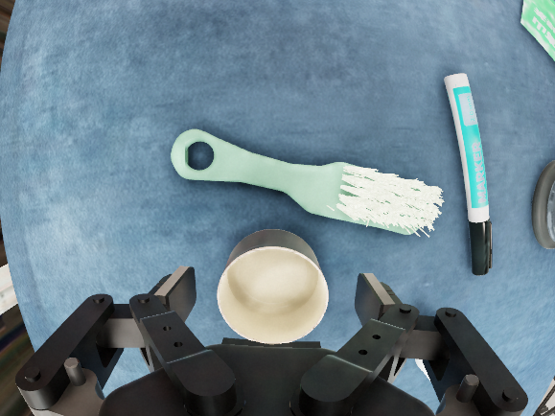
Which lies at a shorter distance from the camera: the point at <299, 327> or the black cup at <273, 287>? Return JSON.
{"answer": "point at <299, 327>"}
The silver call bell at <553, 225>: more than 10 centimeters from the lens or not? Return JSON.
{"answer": true}
